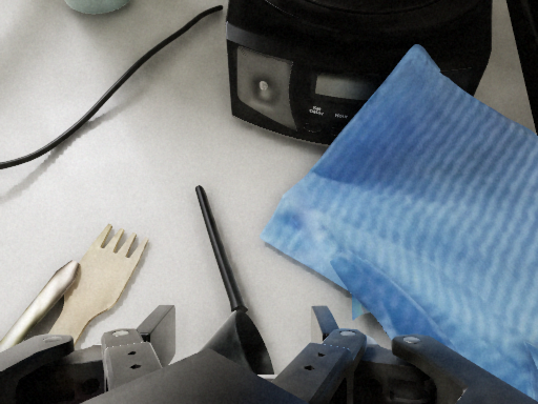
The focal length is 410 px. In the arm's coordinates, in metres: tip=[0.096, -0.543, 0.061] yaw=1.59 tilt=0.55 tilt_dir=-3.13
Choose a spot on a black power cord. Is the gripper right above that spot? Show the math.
Black power cord: at (46, 147)
Spot straight below the gripper: (245, 334)
Offset right in the image: about -0.122 m
Offset up in the image: about 0.108 m
Image right, in the arm's axes = (cos(yaw), sin(yaw)) = (cos(1.59), sin(1.59)) = (-0.019, 1.000)
Image up, in the arm's axes = (-sin(yaw), cos(yaw)) = (-1.000, -0.019)
Move = offset right * image right + offset up * image up = -0.122 * (-0.019, 1.000) + 0.108 * (-1.000, -0.019) = (-0.106, -0.124) m
New position = tip + move = (0.096, -0.543) + (-0.106, -0.124) = (-0.010, -0.667) m
Distance to move = sqrt((-0.106)^2 + (-0.124)^2) = 0.163 m
Lined up (within 0.02 m)? 0.163 >= 0.02, so no
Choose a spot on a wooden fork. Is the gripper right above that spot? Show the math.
Wooden fork: at (90, 287)
Spot straight below the gripper: (245, 334)
Offset right in the image: about -0.079 m
Offset up in the image: about 0.023 m
Image right, in the arm's axes = (cos(yaw), sin(yaw)) = (cos(1.59), sin(1.59)) = (-0.019, 1.000)
Image up, in the arm's axes = (-sin(yaw), cos(yaw)) = (-1.000, -0.019)
Move = offset right * image right + offset up * image up = -0.079 * (-0.019, 1.000) + 0.023 * (-1.000, -0.019) = (-0.021, -0.079) m
New position = tip + move = (0.096, -0.543) + (-0.021, -0.079) = (0.075, -0.622) m
Distance to move = sqrt((-0.021)^2 + (-0.079)^2) = 0.082 m
Lined up (within 0.02 m)? 0.082 >= 0.02, so no
